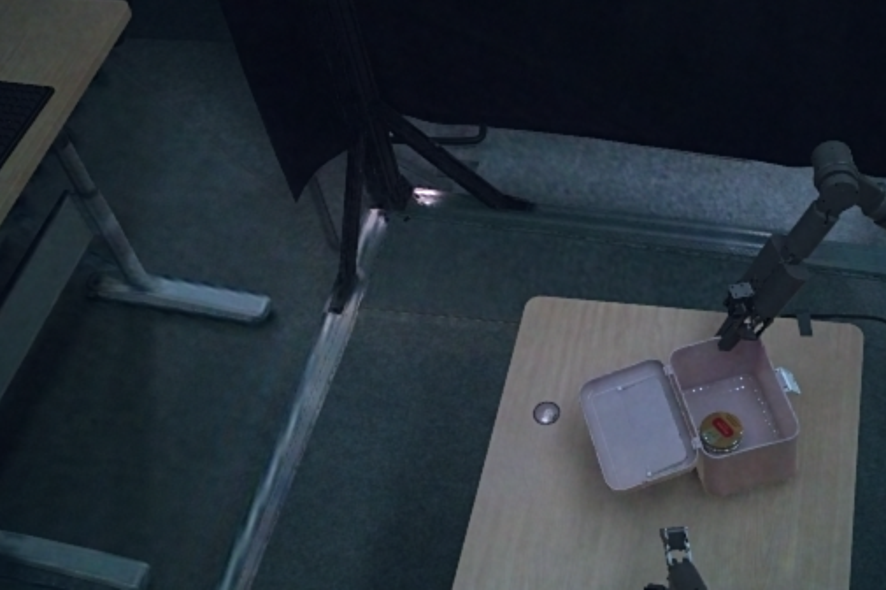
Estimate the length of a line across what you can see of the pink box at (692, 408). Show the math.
Real size: about 24.7 cm
Opposite edges: (676, 347), (716, 496)
Size in the image = sqrt((716 - 676)^2 + (496 - 347)^2) = 154 px
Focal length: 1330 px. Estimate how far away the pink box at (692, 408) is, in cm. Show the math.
Depth = focal length * real size / size in the image = 1330 * 24.7 / 154 = 213.3 cm
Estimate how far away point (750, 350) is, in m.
2.218
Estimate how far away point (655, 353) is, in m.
2.337
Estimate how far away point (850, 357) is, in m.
2.274
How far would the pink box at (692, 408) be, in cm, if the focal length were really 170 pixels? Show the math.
Depth = focal length * real size / size in the image = 170 * 24.7 / 154 = 27.3 cm
